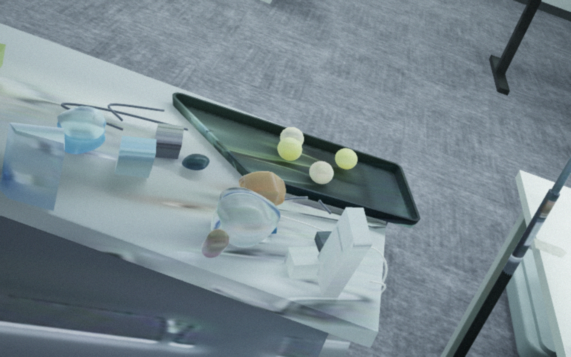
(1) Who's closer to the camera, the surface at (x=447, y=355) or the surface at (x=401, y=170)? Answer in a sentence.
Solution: The surface at (x=401, y=170) is in front.
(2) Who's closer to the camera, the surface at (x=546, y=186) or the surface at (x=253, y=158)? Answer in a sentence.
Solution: The surface at (x=253, y=158) is in front.
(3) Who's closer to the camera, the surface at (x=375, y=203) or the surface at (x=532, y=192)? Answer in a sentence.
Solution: The surface at (x=375, y=203) is in front.
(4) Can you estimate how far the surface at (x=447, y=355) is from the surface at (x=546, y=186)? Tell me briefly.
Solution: Looks like 1.8 feet.
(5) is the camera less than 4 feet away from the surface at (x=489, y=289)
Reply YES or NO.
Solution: NO
